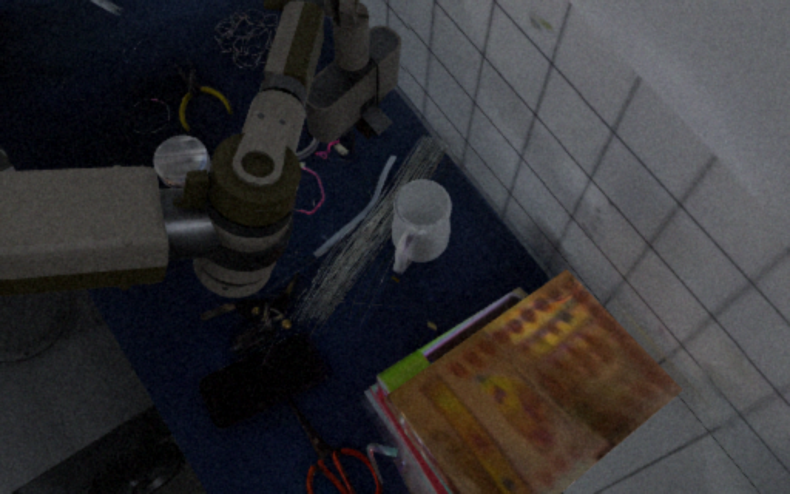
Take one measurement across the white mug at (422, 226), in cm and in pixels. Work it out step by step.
Real size ≈ 7.9 cm
Edges: (391, 226), (450, 226)
Apparent size = 450 − 391 = 59 px
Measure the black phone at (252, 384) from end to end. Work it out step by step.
Real size ≈ 16.1 cm
Edges: (206, 406), (319, 353)
Apparent size = √((319 − 206)² + (406 − 353)²) = 125 px
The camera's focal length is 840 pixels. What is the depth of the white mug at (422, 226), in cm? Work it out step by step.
Depth = focal length × real size / apparent size = 840 × 7.9 / 59 = 112.5 cm
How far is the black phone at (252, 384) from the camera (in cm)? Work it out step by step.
Depth = focal length × real size / apparent size = 840 × 16.1 / 125 = 108.2 cm
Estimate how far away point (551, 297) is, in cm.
106.8
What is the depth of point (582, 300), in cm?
106.7
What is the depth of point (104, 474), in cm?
160.2
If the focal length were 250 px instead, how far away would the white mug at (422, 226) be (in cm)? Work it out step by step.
Depth = focal length × real size / apparent size = 250 × 7.9 / 59 = 33.5 cm
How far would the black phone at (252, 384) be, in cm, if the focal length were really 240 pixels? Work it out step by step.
Depth = focal length × real size / apparent size = 240 × 16.1 / 125 = 30.9 cm
